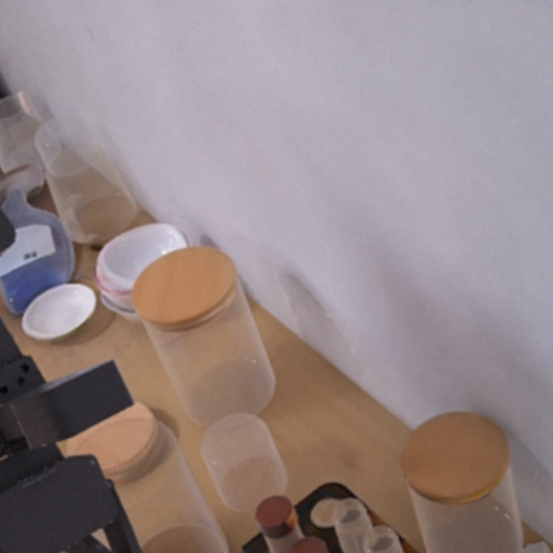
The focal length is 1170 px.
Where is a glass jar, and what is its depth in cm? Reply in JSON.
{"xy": [463, 535], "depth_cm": 93.0}
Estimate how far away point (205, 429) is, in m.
1.177
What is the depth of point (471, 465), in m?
0.911
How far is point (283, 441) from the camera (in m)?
1.142
